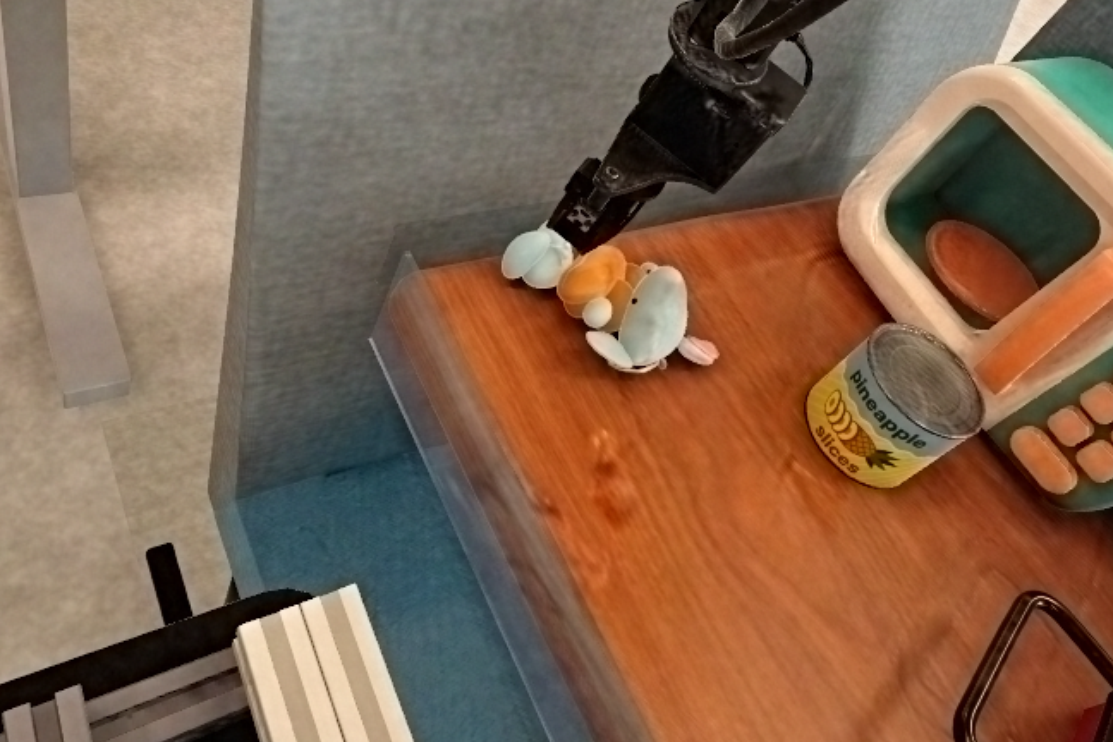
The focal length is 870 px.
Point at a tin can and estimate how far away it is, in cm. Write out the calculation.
Pixel: (866, 402)
Edge pixels: (832, 465), (956, 354)
Size in the image = √((956 - 832)² + (465 - 354)²) = 166 px
Actual size ≈ 8.4 cm
Depth = focal length · actual size / size in the image = 870 · 8.4 / 166 = 44.0 cm
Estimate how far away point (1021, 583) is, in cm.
43.0
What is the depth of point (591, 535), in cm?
36.3
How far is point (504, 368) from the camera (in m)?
0.401
